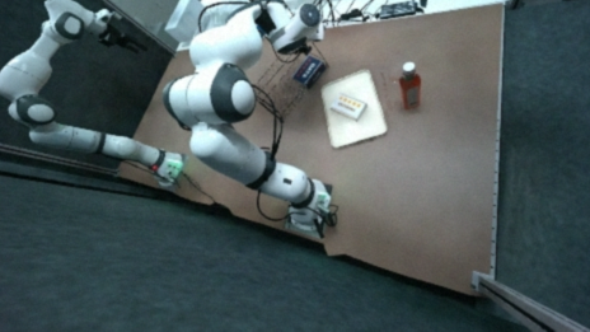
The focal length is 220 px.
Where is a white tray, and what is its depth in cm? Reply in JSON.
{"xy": [337, 131], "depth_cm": 108.7}
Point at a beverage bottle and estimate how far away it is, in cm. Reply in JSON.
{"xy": [408, 92], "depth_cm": 86.2}
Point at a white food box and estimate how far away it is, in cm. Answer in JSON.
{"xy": [342, 102], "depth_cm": 108.9}
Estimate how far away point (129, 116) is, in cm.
183.5
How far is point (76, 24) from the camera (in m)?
0.992
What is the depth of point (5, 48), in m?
1.278
